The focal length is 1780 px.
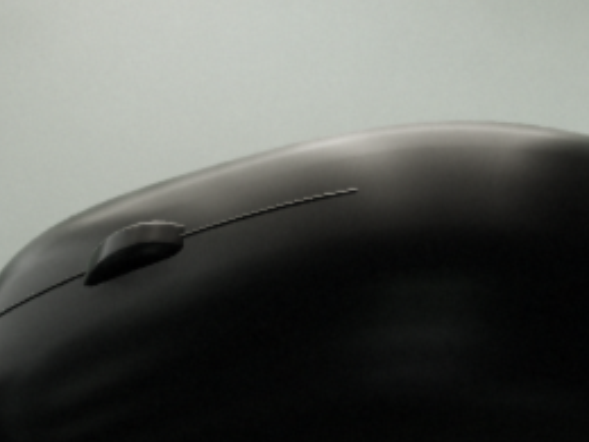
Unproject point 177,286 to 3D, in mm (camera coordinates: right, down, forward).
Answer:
(-14, 8, 217)

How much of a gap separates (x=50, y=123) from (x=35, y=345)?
3.52 inches

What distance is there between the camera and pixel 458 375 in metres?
0.203

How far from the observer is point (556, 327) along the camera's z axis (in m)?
0.204

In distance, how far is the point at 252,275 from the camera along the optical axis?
213 mm

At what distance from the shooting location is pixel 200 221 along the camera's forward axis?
226mm

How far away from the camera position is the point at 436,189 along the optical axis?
0.219m

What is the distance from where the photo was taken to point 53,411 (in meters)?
0.212

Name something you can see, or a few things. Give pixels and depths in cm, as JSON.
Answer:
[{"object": "black computer mouse", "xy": [177, 318], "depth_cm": 21.3}]

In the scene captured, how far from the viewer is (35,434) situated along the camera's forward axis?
21.2 cm

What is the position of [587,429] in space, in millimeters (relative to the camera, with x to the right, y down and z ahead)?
(34, 24, 204)

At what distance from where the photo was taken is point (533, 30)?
32.9 centimetres

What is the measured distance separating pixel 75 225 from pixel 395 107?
0.272 ft
